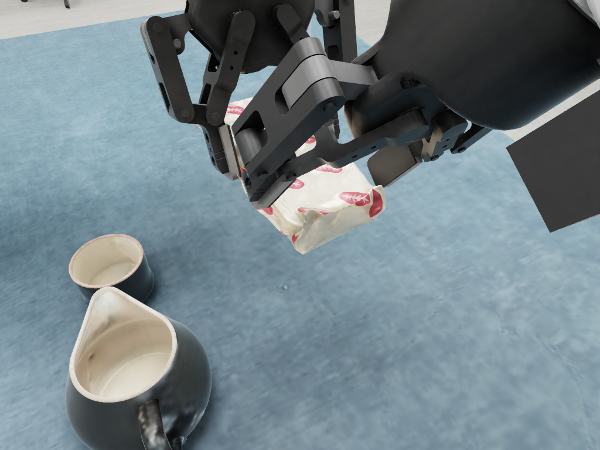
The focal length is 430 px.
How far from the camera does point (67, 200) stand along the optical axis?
17.70 inches

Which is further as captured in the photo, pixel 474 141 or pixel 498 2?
pixel 474 141

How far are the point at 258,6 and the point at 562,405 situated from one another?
0.340 m

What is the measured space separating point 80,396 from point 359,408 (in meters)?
0.179

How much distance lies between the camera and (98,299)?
28.0 centimetres

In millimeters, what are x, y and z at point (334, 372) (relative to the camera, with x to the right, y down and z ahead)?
(26, 111, 319)

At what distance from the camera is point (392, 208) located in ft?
1.472

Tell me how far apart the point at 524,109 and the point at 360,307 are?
244 millimetres

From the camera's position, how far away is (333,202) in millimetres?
267

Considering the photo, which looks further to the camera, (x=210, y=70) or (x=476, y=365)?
(x=476, y=365)

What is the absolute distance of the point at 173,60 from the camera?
0.245 metres

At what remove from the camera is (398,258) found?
1.312 ft

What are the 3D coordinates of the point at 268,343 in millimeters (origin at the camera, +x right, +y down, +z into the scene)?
(-25, 93, 336)

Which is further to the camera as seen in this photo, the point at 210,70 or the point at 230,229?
the point at 230,229

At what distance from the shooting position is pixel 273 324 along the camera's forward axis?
347 mm

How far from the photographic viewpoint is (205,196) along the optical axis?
457 millimetres

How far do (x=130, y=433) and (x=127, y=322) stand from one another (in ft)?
0.258
